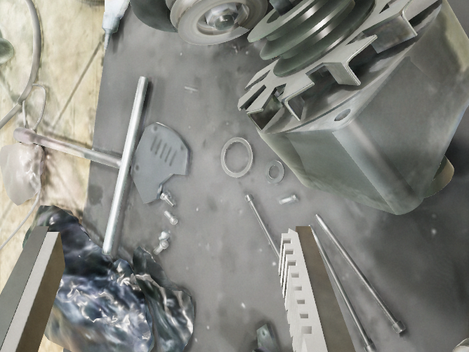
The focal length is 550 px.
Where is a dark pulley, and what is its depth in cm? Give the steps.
Location: (323, 10)
Edge pixels: (299, 2), (334, 45)
Span in pixels = sqrt((334 - 299)^2 + (45 - 2)^2) = 55 px
Actual span: about 3.2 cm
Distance from the camera = focal length * actual span / span in pixels = 550 * 3.2 / 55 = 32.0 cm
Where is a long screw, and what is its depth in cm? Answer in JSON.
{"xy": [372, 348], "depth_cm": 39.6}
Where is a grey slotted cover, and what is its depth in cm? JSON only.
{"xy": [154, 151], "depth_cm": 56.1}
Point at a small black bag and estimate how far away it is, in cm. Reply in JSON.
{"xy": [176, 306], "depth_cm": 51.7}
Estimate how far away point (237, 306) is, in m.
0.486
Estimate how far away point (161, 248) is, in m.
0.545
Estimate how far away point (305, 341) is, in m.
0.105
